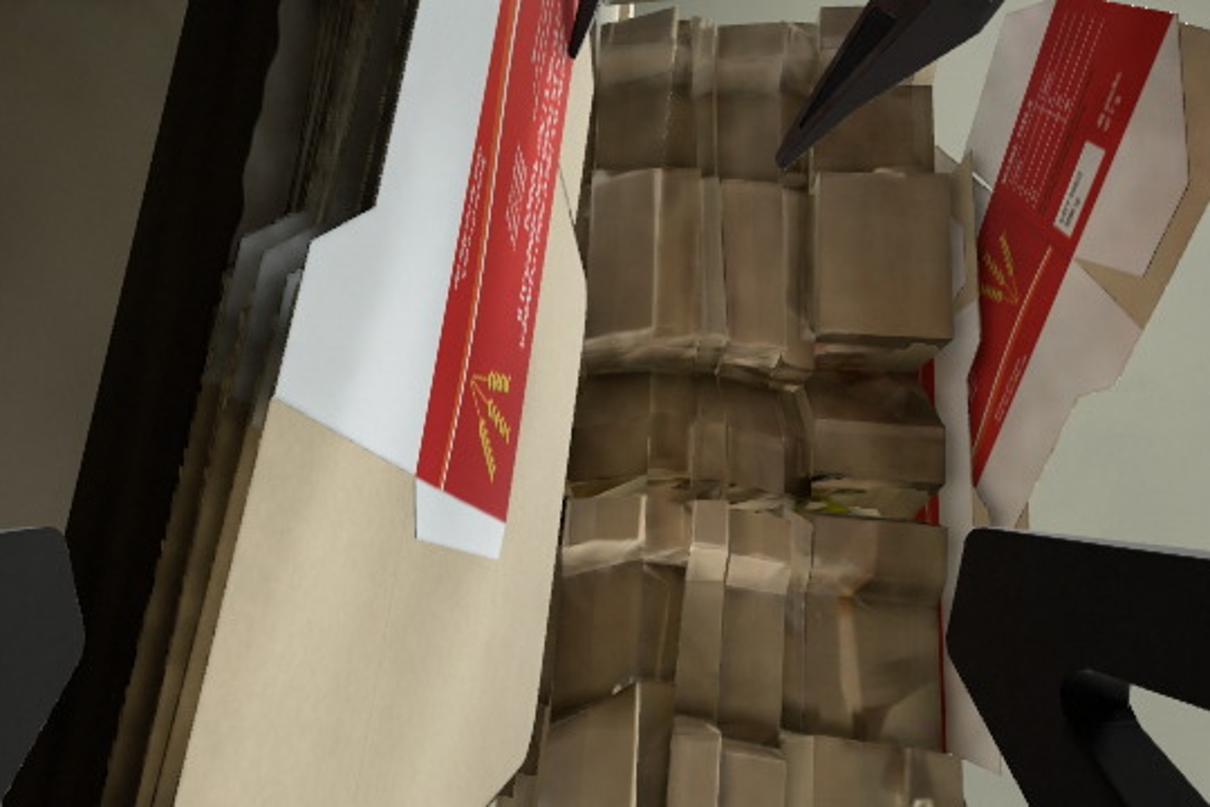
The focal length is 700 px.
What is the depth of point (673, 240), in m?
0.424
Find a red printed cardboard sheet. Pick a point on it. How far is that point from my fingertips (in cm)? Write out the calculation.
Where the fingertips would meet: at (515, 586), depth ≈ 7.2 cm
Red printed cardboard sheet: at (1137, 149), depth ≈ 25.9 cm
Forward = object depth - fingertip depth = 25.9 - 7.2 = 18.7 cm
Right of the fingertips ≈ 22.8 cm
Down from the fingertips ≈ -11.3 cm
Straight-line distance = √(forward² + right² + down²) = √(18.7² + 22.8² + (-11.3)²) = 31.6 cm
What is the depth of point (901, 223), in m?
0.410
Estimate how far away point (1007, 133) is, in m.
0.359
